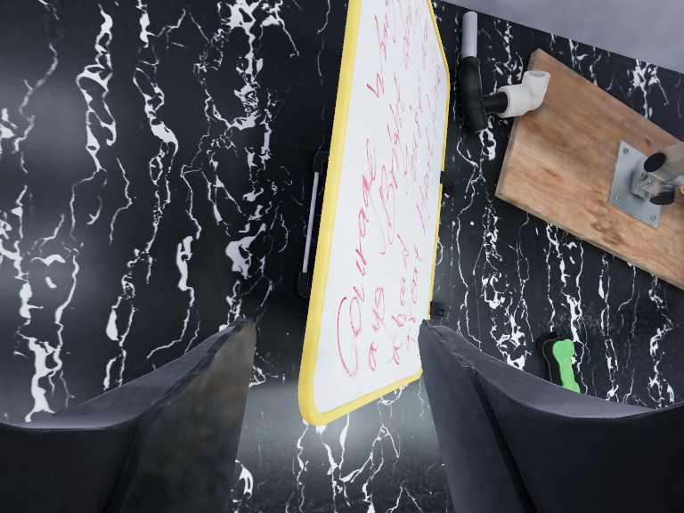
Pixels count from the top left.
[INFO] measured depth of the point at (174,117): 395mm
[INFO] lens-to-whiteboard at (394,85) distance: 285mm
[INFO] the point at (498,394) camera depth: 81mm
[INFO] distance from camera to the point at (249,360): 137mm
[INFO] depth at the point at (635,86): 622mm
